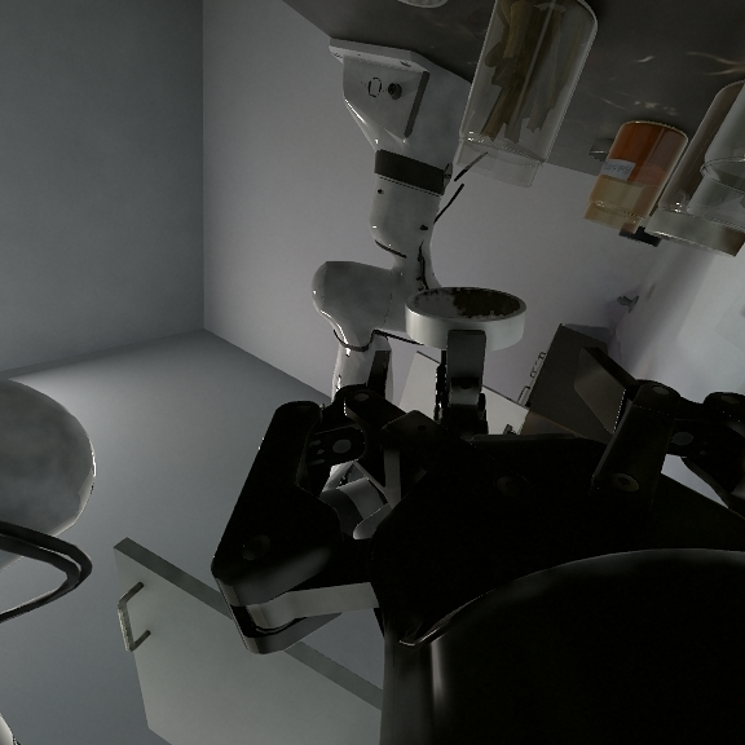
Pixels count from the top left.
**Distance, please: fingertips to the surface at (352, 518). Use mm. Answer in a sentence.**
The distance from the fingertips to the surface at (352, 518) is 261 mm.

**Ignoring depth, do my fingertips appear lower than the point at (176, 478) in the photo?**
No.

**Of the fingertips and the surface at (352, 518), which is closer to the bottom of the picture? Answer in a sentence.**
The surface at (352, 518) is closer to the bottom edge than the fingertips.

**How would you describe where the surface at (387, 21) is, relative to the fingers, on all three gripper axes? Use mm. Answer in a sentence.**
My fingers reach the surface at (387, 21) once I move 59 mm to the left, 228 mm up and 346 mm forward.

